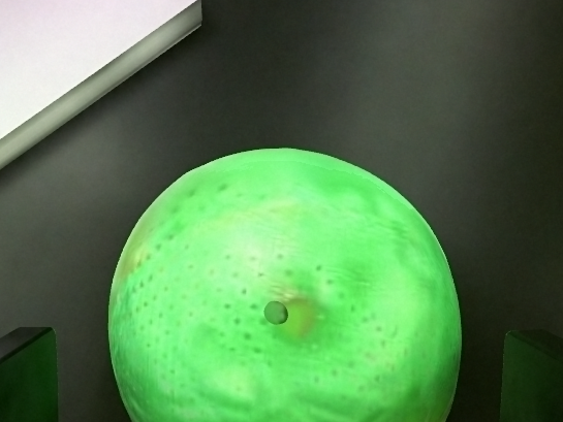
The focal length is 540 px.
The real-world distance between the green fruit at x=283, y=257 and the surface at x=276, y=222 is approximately 6 millimetres.
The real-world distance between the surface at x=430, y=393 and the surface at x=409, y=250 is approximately 25 millimetres.
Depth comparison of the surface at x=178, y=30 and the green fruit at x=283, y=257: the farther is the surface at x=178, y=30.
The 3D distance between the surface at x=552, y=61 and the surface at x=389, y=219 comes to 129 millimetres.
